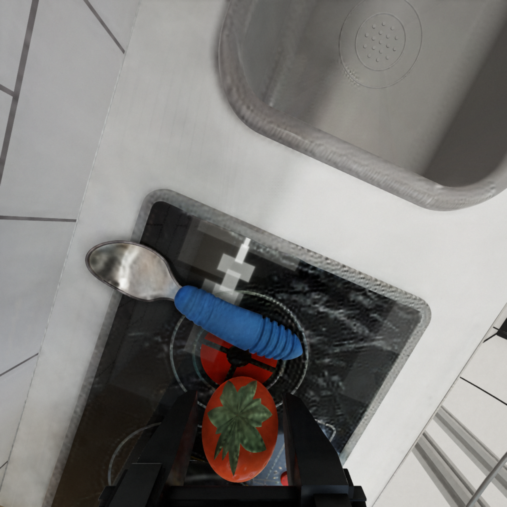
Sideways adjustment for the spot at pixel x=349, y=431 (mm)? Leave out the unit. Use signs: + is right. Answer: 74
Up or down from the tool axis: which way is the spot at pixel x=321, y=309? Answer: up
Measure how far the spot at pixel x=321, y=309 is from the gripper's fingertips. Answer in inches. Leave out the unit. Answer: 2.9
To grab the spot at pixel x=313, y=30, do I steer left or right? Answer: right
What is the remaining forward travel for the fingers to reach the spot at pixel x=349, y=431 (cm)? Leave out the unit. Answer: 1.1
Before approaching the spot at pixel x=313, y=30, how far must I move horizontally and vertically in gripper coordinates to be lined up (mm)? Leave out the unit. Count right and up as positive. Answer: 55, 258
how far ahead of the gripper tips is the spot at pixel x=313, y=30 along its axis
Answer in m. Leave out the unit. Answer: 0.072
